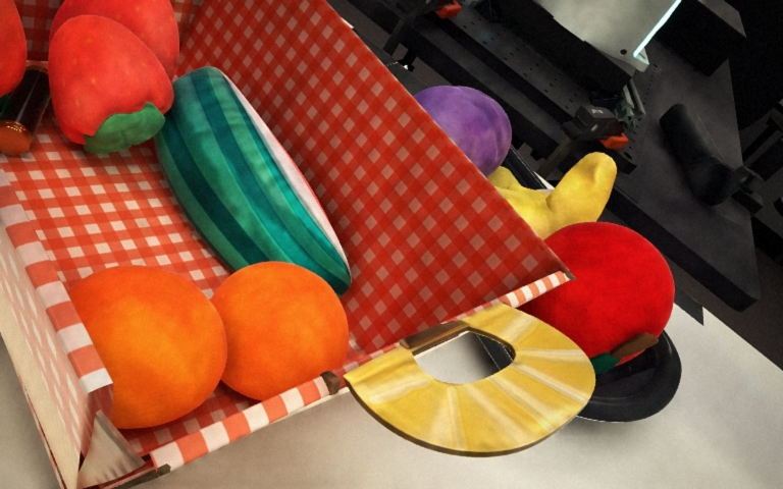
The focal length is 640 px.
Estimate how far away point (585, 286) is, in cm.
31.7
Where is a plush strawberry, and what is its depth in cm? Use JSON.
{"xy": [108, 115], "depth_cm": 25.6}
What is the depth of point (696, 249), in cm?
58.3
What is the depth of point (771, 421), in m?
0.468
